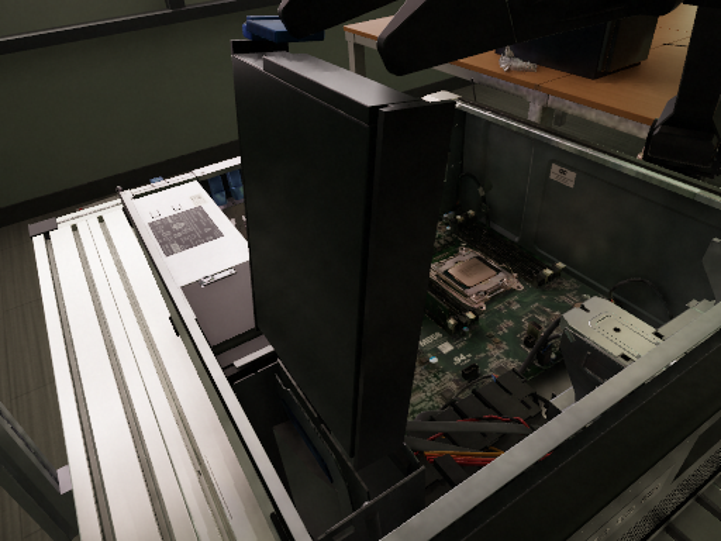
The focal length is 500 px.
More than 90 centimetres between the camera and the spot at pixel (704, 155)? Answer in JSON.
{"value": false}
Give me the range from the camera to the cpu at (478, 275). Report lengths in centimeters. Roughly is fine. Answer in JSON.
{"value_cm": 57}
Tell me the distance between the camera and the black rectangular box at (356, 159). Report lengths in centimeters. Roughly is fine. Answer in JSON.
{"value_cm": 14}
Determine whether the spot at pixel (466, 245) or the spot at pixel (556, 52) is closer to the camera. Answer in JSON.
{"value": "spot at pixel (466, 245)"}
